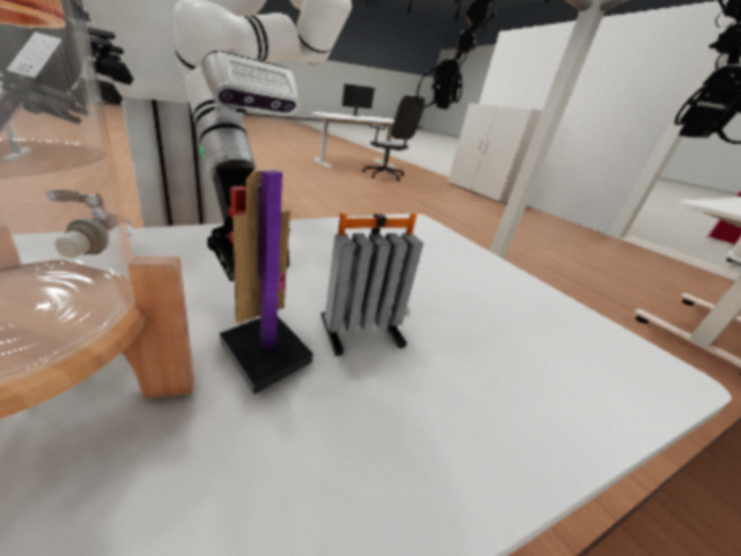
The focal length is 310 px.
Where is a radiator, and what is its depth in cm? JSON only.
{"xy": [380, 291], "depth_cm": 36.2}
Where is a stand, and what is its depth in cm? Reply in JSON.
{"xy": [273, 355], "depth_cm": 32.2}
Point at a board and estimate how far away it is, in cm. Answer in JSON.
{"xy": [246, 256], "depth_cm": 28.2}
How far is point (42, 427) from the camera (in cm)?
25.0
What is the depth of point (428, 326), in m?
0.414
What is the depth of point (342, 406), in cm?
29.4
